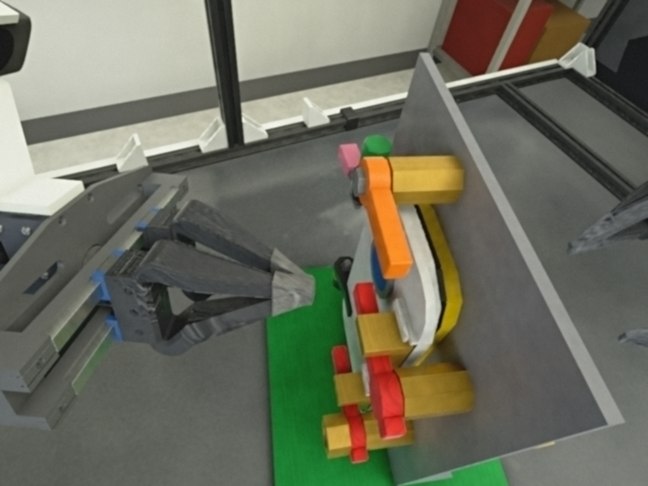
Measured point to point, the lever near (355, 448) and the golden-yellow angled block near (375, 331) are 10 centimetres apart.
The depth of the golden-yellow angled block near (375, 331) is 17 centimetres.
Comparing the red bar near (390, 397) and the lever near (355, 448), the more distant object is the lever.
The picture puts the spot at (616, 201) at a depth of 49 centimetres.
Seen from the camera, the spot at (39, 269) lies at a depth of 15 centimetres.
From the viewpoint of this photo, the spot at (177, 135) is 157 centimetres away.
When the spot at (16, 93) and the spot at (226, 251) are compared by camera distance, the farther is the spot at (16, 93).
